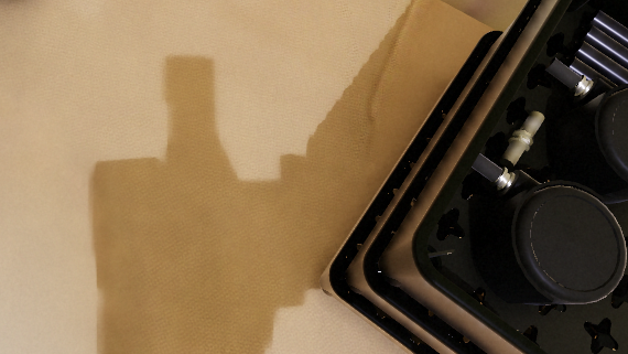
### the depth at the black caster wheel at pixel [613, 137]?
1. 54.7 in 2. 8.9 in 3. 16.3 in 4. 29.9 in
2. 8.9 in

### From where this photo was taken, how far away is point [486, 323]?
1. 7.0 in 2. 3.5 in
1. 7.0 in

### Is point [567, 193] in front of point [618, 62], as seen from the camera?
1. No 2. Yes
2. Yes

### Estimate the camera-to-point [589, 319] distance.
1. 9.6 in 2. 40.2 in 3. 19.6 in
1. 9.6 in

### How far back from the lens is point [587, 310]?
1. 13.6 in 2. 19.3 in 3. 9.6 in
3. 9.6 in

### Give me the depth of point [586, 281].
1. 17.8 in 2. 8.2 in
2. 8.2 in

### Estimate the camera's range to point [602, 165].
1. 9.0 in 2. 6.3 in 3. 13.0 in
1. 9.0 in

